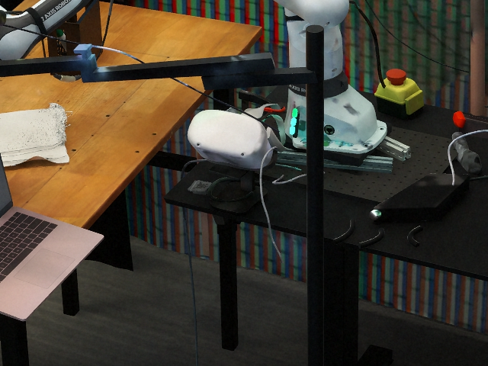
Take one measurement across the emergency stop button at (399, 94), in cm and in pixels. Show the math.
Actual span ≈ 10.1 cm
Endpoints: (382, 112), (414, 80)
Span in pixels = sqrt((414 - 382)^2 + (112 - 80)^2) = 45 px
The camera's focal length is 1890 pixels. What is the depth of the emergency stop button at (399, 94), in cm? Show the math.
Distance from the camera = focal length * actual span / span in pixels = 1890 * 10.1 / 45 = 424.2 cm
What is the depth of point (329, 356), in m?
4.325
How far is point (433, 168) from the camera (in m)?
4.020
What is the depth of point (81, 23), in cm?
414.8
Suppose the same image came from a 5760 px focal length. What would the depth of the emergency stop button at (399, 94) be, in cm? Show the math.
Distance from the camera = focal length * actual span / span in pixels = 5760 * 10.1 / 45 = 1292.8 cm
